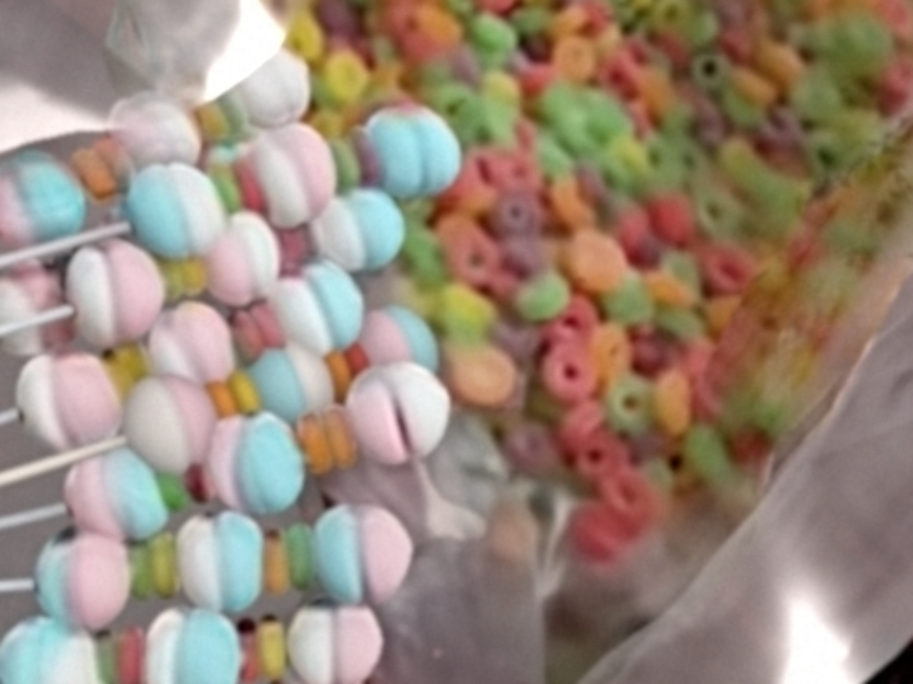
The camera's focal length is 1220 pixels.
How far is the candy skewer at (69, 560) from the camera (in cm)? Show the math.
Real size: about 2.7 cm
Opposite edges: (67, 525), (75, 626)
Size in the image = sqrt((75 - 67)^2 + (626 - 525)^2) = 101 px
Distance from the camera = focal length * real size / size in the image = 1220 * 2.7 / 101 = 32.6 cm
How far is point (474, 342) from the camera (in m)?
0.367
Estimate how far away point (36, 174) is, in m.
0.332
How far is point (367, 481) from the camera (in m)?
0.363
